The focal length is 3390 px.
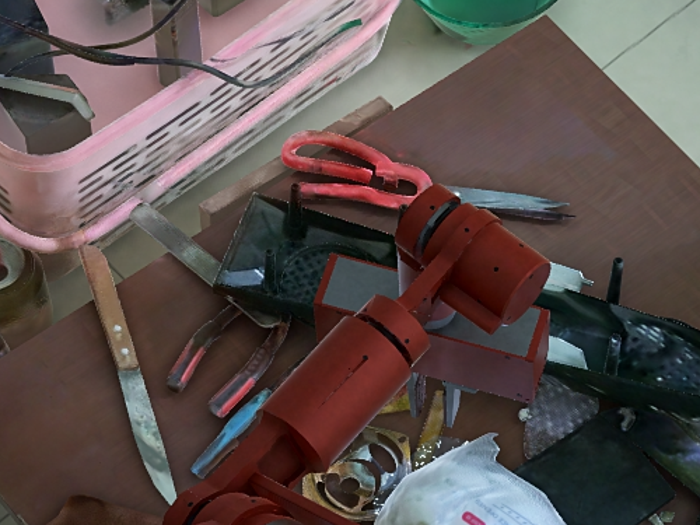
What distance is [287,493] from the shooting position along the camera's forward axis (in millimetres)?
2161

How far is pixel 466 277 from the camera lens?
7.368 feet

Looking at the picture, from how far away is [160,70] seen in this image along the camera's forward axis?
2939 millimetres

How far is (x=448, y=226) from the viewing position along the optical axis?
225.1 centimetres

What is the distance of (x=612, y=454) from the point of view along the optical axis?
8.452 feet

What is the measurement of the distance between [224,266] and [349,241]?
4.05 inches

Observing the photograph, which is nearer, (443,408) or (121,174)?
(443,408)

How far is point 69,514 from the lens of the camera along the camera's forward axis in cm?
254.8

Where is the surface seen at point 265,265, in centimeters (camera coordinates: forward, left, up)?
(261.7, 6.5, -0.2)

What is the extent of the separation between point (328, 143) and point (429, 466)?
314mm

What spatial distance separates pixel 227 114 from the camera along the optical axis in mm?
2816

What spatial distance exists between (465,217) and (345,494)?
1.240ft

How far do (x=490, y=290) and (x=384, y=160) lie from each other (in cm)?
48.7

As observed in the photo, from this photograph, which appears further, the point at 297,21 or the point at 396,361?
the point at 297,21

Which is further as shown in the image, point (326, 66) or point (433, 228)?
point (326, 66)

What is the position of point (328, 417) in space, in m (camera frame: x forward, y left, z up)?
(2.194, 0.014, -0.101)

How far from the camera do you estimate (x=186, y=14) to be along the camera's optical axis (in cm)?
287.5

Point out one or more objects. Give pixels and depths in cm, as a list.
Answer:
- black plastic housing (637, 345): 262.1 cm
- red black pliers (237, 389): 259.9 cm
- steel ruler (149, 220): 270.2 cm
